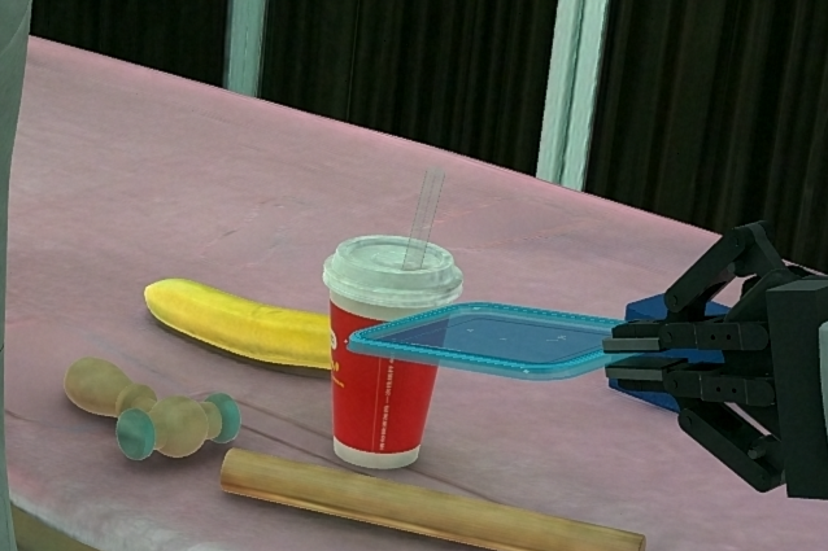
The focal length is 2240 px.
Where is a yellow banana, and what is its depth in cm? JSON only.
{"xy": [258, 331], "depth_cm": 146.5}
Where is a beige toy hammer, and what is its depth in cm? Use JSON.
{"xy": [199, 422], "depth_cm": 131.5}
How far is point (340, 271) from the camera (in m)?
1.303
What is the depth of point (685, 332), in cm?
106.2
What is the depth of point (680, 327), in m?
1.063
